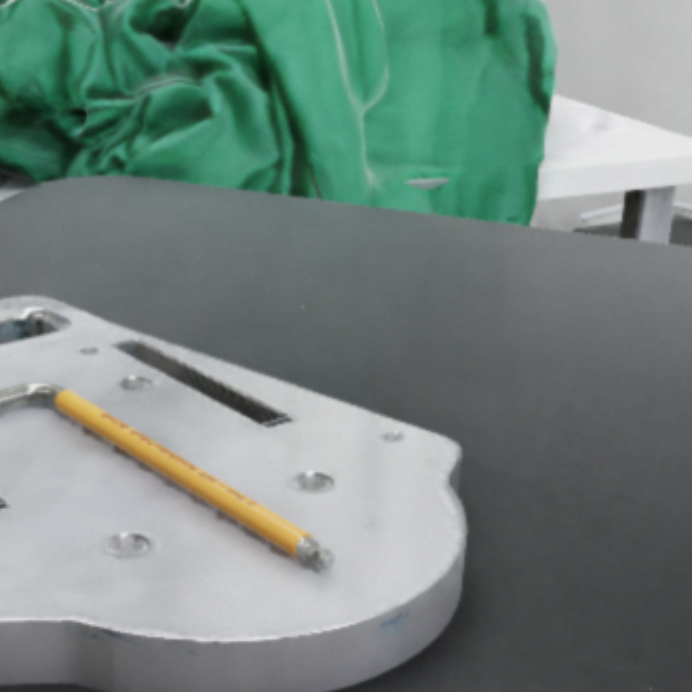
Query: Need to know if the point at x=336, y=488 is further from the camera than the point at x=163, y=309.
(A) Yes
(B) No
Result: B
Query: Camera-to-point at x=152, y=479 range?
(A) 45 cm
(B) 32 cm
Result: A
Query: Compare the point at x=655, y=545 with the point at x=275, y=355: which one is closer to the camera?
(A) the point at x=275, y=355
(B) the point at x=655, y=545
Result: B
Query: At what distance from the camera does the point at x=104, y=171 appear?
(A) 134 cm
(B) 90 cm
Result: B
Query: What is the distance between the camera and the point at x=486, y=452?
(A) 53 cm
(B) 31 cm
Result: A
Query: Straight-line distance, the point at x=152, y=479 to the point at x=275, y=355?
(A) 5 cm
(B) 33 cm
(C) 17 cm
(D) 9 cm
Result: C
